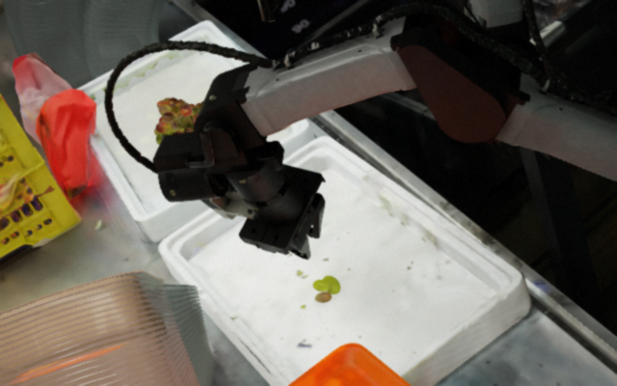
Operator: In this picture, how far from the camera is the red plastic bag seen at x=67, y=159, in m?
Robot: 1.80
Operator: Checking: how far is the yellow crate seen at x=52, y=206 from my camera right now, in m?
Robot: 1.75
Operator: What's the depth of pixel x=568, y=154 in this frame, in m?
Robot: 1.07
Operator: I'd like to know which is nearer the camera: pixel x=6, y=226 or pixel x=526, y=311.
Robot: pixel x=526, y=311
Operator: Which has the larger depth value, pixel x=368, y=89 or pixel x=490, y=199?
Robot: pixel x=490, y=199
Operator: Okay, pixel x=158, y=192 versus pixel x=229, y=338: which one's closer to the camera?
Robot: pixel x=229, y=338
